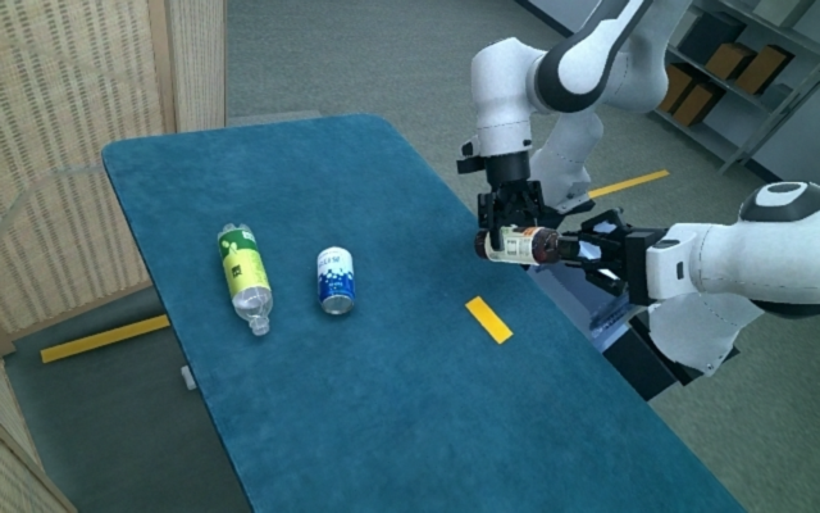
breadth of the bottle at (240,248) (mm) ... 60
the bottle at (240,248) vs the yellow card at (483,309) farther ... yellow card
